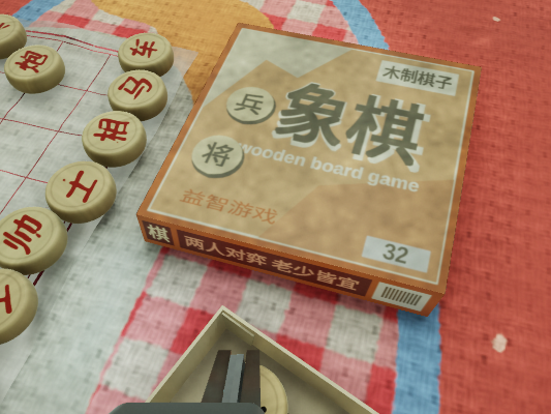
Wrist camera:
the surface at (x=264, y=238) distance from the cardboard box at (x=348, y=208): 3.6 centimetres
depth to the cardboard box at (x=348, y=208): 19.1 centimetres
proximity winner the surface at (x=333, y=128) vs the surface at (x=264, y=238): the surface at (x=264, y=238)
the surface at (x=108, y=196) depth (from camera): 20.5 centimetres
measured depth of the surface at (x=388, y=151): 20.6 centimetres
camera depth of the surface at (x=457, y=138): 21.0 centimetres
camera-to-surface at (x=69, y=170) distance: 21.1 centimetres
